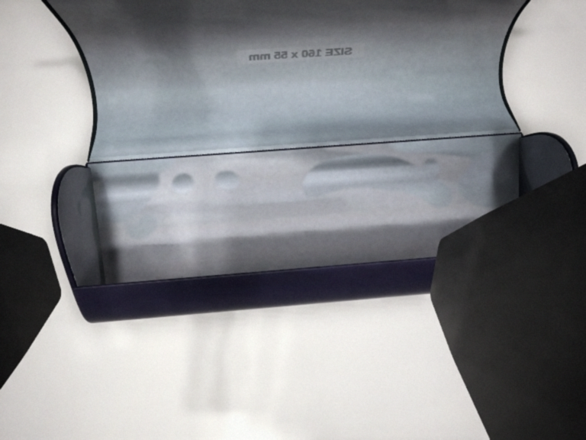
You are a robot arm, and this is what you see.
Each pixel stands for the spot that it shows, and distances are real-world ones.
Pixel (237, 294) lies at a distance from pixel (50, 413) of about 0.089 m.
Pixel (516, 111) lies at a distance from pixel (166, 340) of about 0.167 m.
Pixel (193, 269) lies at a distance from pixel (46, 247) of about 0.111 m.
